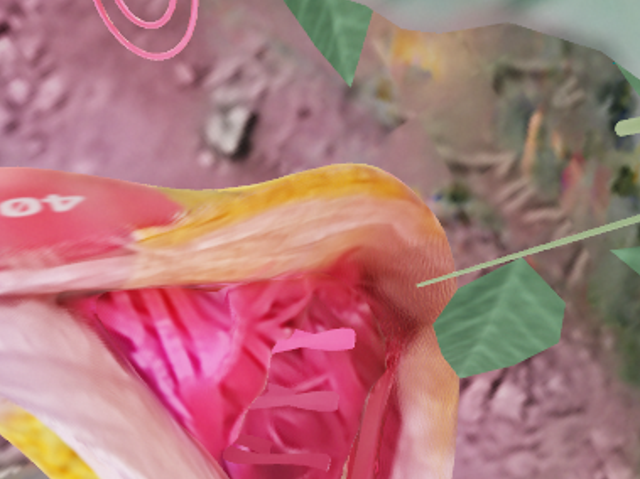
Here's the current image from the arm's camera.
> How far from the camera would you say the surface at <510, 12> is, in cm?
20.5 centimeters.
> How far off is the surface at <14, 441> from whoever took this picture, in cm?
24.3 centimeters.
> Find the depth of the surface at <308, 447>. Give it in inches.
17.3 inches.
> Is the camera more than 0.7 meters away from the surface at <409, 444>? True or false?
False.
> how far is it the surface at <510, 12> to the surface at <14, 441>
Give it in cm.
22.3 centimeters.
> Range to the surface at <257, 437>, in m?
0.432 meters.
